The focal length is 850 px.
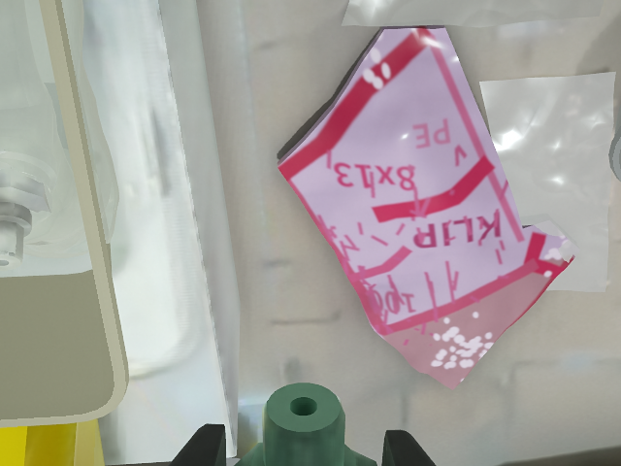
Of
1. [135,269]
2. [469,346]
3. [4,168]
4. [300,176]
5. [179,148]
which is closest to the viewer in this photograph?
[4,168]

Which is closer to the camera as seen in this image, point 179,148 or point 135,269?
point 179,148

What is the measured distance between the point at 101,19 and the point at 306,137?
0.142 meters

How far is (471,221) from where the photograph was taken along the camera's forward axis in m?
0.397

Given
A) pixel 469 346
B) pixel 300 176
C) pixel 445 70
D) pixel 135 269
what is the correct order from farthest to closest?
pixel 469 346
pixel 300 176
pixel 445 70
pixel 135 269

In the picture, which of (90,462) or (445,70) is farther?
(445,70)

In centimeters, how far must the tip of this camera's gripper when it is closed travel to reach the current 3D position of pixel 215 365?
21.4

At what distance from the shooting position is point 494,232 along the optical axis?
40.9 cm

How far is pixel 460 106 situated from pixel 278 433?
290mm

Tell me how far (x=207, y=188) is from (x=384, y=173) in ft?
0.286

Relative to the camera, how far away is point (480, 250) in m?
0.412

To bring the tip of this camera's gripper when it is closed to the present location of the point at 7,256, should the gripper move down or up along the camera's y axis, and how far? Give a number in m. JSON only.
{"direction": "up", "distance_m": 0.026}

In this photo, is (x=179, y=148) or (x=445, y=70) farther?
(x=445, y=70)

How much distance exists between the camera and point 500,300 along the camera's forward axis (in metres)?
0.431

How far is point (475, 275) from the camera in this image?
1.371 feet

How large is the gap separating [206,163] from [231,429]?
0.357 feet

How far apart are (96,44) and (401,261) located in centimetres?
20.6

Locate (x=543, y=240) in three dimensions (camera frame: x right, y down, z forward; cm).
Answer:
(11.4, 0.4, 41.4)

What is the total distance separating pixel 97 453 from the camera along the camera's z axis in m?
0.324

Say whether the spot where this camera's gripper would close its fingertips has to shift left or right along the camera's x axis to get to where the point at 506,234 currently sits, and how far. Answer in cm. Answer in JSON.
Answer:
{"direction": "right", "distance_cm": 9.5}

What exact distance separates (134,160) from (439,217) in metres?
0.166

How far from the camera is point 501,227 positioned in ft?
1.334

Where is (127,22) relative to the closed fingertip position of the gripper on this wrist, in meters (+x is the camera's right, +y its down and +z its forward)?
(-0.052, -0.091, 0.129)

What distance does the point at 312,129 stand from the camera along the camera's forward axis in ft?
1.215

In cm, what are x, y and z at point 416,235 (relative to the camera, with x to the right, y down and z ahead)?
(5.0, 0.1, 39.8)

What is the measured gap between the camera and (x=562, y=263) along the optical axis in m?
0.424

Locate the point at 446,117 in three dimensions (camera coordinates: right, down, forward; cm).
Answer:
(5.9, -4.9, 36.5)
